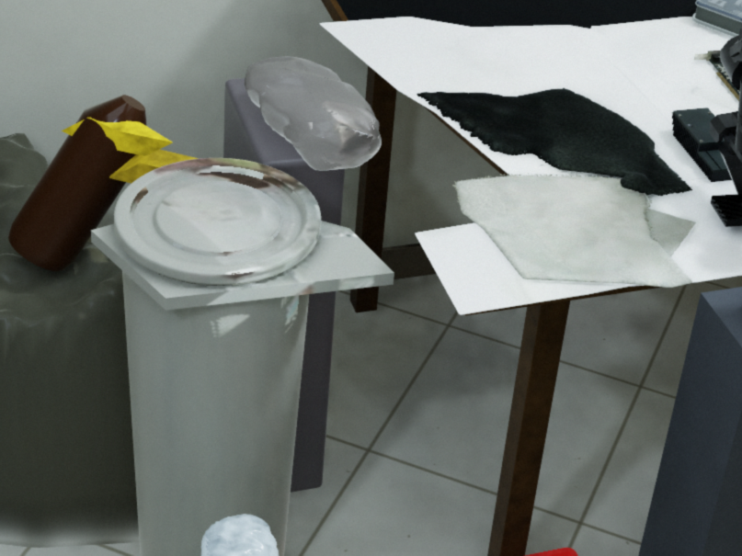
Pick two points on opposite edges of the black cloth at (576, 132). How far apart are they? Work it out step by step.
Physical span ~ 34.3 cm
Edge pixels: (434, 92), (659, 156)
Span in the image = sqrt((659 - 434)**2 + (156 - 92)**2) = 234 px
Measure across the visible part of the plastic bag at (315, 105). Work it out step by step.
Physical span ~ 12.1 cm
Edge pixels: (284, 137), (341, 80)
Span in the image = sqrt((341 - 284)**2 + (137 - 80)**2) = 81 px
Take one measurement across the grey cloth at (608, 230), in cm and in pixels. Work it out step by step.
Physical span ~ 28.4 cm
Edge pixels: (473, 222), (687, 235)
Span in the image = sqrt((687 - 473)**2 + (235 - 222)**2) = 214 px
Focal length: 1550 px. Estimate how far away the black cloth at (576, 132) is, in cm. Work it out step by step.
Distance from the camera = focal length * physical span / span in the image = 1550 * 34.3 / 234 = 227.2 cm
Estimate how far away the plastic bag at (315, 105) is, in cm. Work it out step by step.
Distance from the camera = focal length * physical span / span in the image = 1550 * 12.1 / 81 = 231.5 cm
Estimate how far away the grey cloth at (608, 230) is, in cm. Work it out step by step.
Distance from the camera = focal length * physical span / span in the image = 1550 * 28.4 / 214 = 205.7 cm
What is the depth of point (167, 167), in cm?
222.6
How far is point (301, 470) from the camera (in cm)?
265.8
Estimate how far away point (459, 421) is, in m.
2.88
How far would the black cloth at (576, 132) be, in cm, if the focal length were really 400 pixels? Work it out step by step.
Distance from the camera = focal length * physical span / span in the image = 400 * 34.3 / 234 = 58.6 cm
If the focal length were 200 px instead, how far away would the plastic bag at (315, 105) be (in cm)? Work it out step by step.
Distance from the camera = focal length * physical span / span in the image = 200 * 12.1 / 81 = 29.9 cm
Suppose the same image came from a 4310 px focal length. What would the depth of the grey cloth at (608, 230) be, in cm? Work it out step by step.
Distance from the camera = focal length * physical span / span in the image = 4310 * 28.4 / 214 = 572.0 cm
